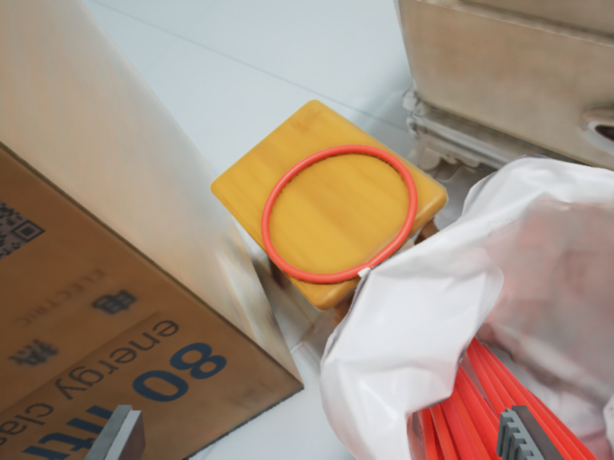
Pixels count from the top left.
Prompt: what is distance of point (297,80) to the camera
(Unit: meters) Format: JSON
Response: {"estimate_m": 1.070}

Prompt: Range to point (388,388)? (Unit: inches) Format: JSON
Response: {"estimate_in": 13.4}

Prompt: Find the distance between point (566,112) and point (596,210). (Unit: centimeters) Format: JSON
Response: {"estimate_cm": 23.1}

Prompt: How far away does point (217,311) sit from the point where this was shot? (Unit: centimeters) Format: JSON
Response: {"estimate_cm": 52.6}

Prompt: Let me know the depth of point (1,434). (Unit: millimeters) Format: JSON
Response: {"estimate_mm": 516}

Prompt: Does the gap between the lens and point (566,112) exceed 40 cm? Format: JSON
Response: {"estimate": true}

